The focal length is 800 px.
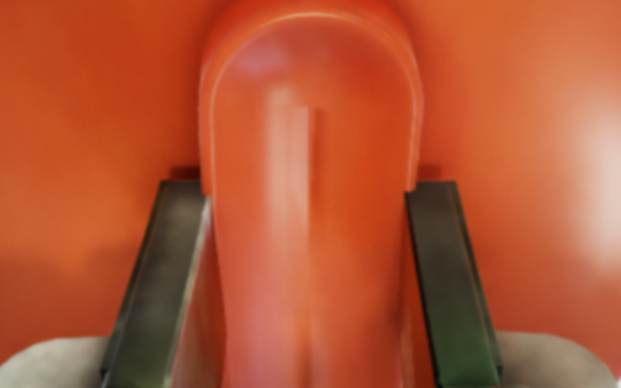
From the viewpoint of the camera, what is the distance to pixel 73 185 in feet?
0.375

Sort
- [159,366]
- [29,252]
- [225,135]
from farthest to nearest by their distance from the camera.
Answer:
1. [29,252]
2. [225,135]
3. [159,366]

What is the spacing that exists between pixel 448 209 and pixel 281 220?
0.022m

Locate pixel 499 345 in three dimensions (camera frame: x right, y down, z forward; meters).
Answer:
(0.020, 0.016, 0.083)

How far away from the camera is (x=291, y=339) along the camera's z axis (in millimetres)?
115

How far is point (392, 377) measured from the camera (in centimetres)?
11.5

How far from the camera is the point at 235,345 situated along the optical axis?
0.112m

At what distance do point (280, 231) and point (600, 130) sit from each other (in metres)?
0.047

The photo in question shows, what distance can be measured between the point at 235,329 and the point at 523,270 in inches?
1.78

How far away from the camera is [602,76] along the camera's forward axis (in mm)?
107

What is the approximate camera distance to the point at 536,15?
104 mm

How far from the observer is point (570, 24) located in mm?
104

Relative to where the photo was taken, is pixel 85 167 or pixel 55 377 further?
pixel 85 167

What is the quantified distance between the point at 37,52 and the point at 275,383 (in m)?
0.057

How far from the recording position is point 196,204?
99mm

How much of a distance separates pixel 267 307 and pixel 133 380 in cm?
3.7

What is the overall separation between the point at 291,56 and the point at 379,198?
0.072 ft

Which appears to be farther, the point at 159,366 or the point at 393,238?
the point at 393,238

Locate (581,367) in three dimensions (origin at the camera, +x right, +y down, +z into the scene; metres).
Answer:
(0.027, 0.018, 0.080)

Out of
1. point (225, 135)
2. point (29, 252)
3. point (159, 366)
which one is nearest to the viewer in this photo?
point (159, 366)

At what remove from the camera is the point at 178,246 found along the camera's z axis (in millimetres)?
92

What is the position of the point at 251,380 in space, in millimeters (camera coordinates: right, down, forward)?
(-9, 27, 117)

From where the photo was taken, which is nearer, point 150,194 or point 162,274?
point 162,274
